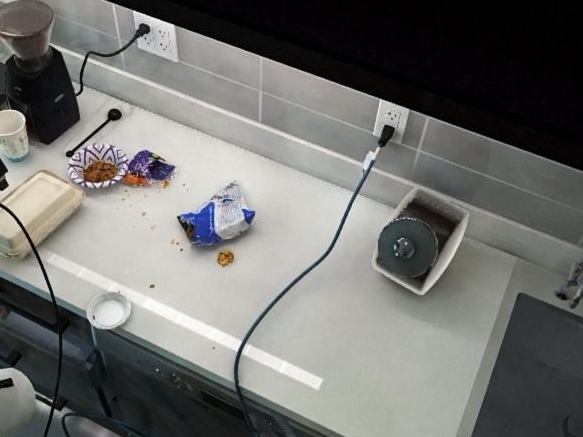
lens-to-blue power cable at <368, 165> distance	1.5 m
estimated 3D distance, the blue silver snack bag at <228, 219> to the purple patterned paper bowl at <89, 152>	0.4 m
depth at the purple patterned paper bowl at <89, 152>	1.7 m
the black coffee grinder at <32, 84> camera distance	1.6 m
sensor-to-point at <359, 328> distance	1.5 m
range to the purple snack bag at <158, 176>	1.7 m
